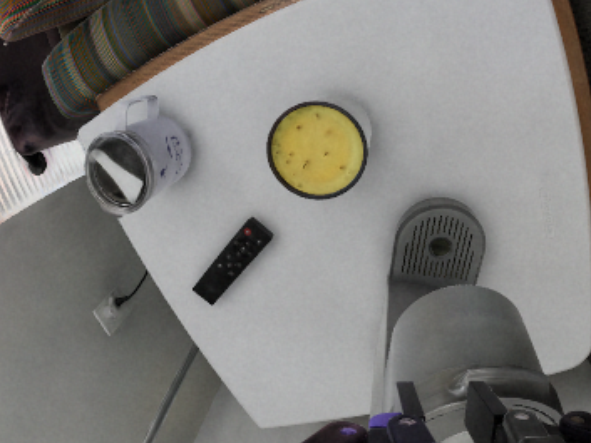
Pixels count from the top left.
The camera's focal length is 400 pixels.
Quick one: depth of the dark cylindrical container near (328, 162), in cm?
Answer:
approx. 35.7 cm
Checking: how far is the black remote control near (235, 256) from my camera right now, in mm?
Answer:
approx. 516 mm
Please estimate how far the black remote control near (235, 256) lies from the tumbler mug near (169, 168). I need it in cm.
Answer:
approx. 14.9 cm
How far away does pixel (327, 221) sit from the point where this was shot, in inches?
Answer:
approx. 19.0 in
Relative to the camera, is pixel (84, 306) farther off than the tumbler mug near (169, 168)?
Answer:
yes
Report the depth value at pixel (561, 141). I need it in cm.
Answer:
approx. 37.3 cm
